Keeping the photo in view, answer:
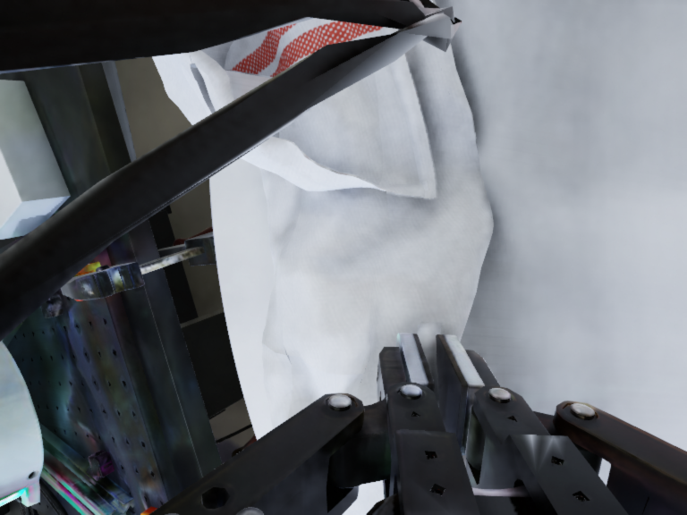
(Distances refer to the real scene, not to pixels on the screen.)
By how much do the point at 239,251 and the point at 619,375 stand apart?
0.738ft

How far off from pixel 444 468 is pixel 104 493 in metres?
0.44

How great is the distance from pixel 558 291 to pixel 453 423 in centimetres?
9.7

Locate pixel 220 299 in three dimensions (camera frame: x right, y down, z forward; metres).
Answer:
(-0.389, 0.132, 1.524)

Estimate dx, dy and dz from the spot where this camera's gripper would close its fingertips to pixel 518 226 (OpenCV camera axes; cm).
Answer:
(4.9, -4.9, 4.2)

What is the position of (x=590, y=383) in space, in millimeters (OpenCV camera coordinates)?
(106, 54, 206)

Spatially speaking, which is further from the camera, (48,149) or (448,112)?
(48,149)

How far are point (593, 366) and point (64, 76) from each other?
1.268ft

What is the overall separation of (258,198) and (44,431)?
391 mm

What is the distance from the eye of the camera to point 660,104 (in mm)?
172

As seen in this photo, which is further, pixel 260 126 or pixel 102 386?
pixel 102 386

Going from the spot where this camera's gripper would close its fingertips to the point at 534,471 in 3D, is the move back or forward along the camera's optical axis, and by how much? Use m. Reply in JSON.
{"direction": "back", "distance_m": 0.079}

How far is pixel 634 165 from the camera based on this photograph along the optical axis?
180 mm

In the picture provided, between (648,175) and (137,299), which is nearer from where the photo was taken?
(648,175)

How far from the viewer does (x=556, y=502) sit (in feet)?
0.27

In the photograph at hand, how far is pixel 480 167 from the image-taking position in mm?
214

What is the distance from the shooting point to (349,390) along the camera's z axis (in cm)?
17.9

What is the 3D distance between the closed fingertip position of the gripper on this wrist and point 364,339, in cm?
2.5

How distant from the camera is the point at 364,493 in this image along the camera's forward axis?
181mm

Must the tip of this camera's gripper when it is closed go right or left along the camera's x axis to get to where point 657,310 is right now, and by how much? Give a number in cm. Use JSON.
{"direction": "right", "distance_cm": 9.4}

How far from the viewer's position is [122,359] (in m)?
0.37

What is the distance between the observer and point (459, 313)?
0.17 meters

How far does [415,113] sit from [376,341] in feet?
0.31

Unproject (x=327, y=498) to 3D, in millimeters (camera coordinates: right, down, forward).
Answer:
(-4, 57, 113)

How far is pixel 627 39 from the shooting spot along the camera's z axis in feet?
0.57

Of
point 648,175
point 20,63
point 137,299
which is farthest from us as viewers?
point 137,299

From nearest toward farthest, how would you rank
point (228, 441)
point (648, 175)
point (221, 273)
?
point (648, 175)
point (221, 273)
point (228, 441)
